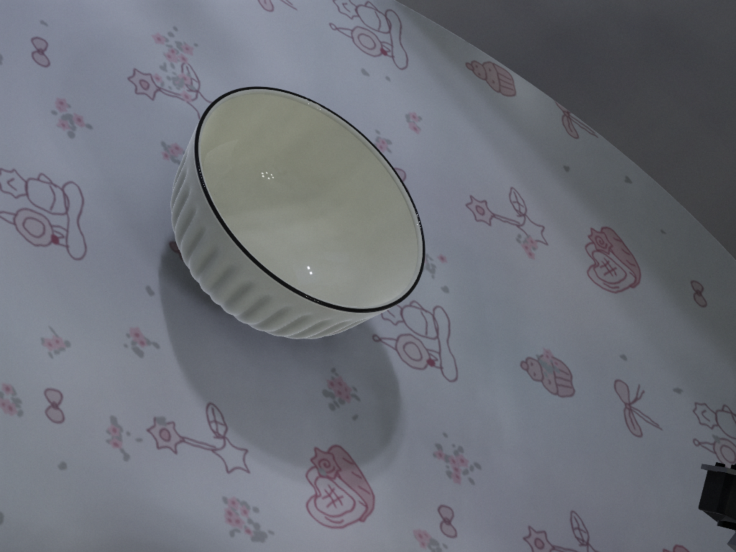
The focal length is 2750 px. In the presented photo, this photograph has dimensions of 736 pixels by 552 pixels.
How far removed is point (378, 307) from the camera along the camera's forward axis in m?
1.186

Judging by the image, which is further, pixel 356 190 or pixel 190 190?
pixel 356 190

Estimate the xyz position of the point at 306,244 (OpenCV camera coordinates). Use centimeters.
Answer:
(-2.8, -1.4, 125.9)

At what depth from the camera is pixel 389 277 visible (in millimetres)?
1231

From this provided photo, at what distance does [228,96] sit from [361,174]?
0.261 ft

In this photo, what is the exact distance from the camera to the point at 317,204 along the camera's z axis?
126.3 centimetres

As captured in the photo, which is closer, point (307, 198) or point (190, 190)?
point (190, 190)

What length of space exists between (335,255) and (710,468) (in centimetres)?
24.2

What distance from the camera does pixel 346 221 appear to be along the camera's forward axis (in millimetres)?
1259

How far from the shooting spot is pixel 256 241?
1.250 m

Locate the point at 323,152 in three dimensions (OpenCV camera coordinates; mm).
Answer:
(-20, -56, 1255)

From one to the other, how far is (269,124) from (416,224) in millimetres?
81

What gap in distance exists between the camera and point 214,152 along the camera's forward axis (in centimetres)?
123.5

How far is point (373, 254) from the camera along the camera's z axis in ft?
4.094

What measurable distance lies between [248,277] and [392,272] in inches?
3.60

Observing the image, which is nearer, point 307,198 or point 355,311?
point 355,311

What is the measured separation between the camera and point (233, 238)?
1.157 meters
